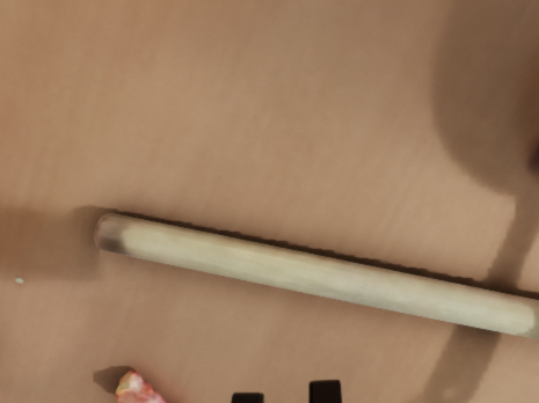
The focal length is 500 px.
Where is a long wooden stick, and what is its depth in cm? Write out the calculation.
Position in the image: (256, 266)
Edges: (378, 307), (386, 268)
Apparent size = sqrt((386 - 378)**2 + (307 - 268)**2) = 40 px
Physical size ~ 1.2 cm
Depth = focal length * physical size / apparent size = 500 * 1.2 / 40 = 15.0 cm
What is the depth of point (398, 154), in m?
0.151
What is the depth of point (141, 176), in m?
0.153
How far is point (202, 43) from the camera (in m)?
0.139
